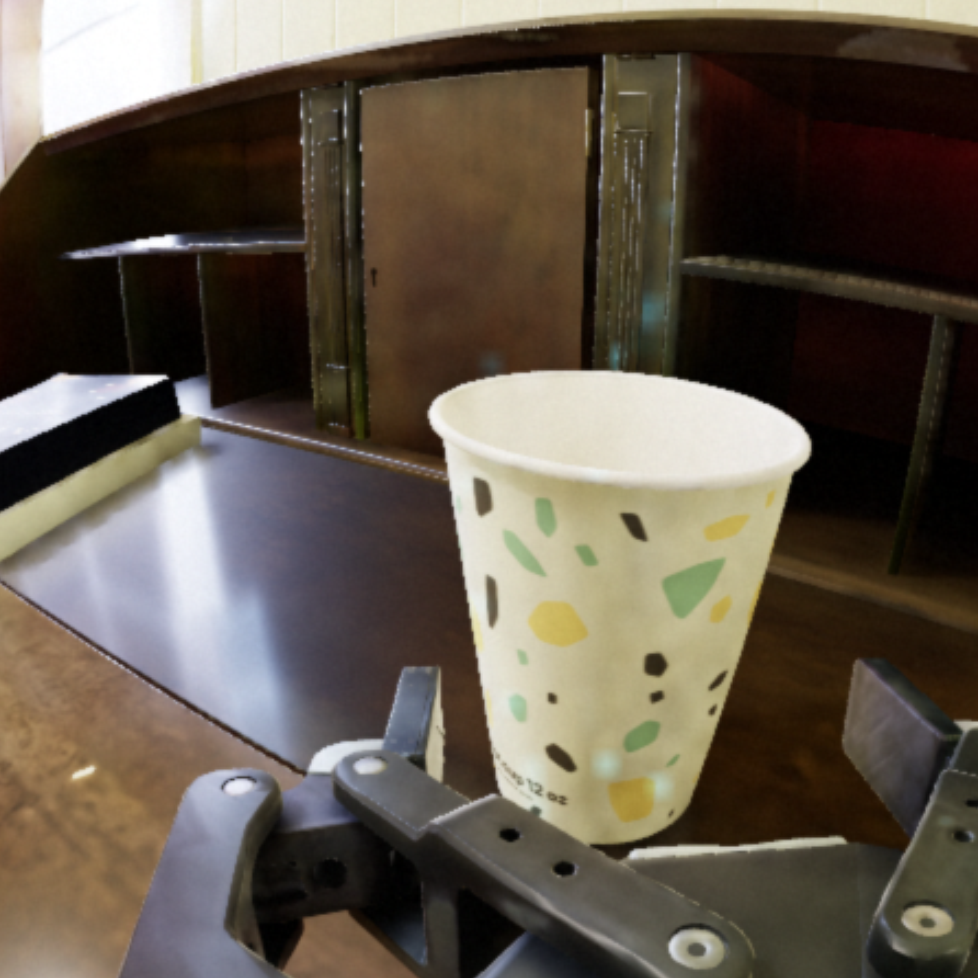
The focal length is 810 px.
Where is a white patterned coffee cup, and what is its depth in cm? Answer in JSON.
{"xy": [643, 569], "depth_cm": 16.2}
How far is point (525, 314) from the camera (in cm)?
40.8
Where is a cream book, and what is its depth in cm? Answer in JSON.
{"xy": [187, 433], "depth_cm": 51.0}
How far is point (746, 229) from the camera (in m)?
0.41
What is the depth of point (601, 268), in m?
0.37
